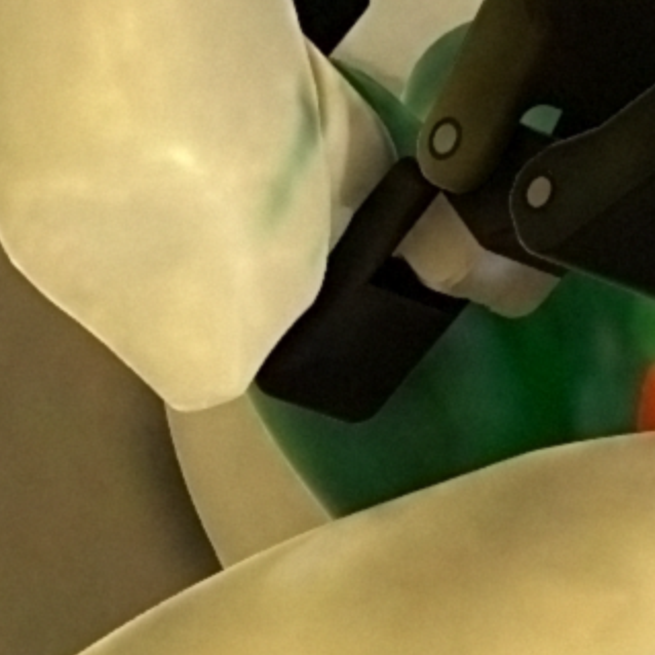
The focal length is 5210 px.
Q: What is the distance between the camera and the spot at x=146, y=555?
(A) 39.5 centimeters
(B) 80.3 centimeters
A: B
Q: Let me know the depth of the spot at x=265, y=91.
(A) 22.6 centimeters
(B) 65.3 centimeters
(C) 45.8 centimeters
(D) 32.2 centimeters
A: B
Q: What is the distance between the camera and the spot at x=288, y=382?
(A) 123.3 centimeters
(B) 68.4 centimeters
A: B
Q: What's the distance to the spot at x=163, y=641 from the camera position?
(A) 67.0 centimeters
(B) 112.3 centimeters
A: A
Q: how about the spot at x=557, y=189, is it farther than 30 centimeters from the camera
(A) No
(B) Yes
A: B
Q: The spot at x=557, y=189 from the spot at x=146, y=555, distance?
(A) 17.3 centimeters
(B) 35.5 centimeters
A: A
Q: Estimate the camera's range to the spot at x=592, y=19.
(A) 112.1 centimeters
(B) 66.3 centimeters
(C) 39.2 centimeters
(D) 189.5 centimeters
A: B
